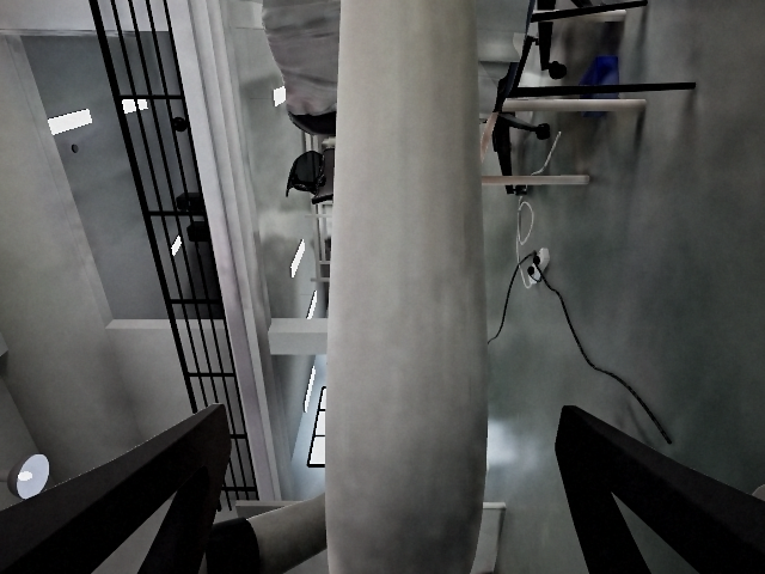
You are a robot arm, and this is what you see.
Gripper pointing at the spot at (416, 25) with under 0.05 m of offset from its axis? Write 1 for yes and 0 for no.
0
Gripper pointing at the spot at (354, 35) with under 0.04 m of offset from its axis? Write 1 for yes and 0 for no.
0
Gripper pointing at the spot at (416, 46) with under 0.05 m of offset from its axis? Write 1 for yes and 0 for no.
0
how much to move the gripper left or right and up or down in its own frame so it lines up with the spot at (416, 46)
right: 0.004 m / up: 0.084 m
